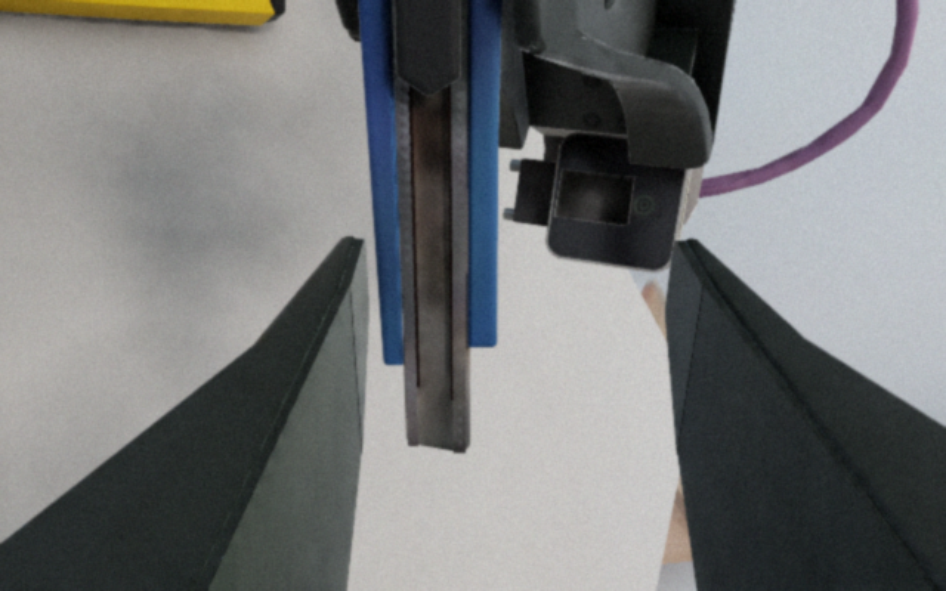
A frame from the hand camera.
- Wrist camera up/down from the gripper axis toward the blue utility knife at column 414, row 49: up
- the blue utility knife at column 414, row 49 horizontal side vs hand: left
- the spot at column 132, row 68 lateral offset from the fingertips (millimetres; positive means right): -145
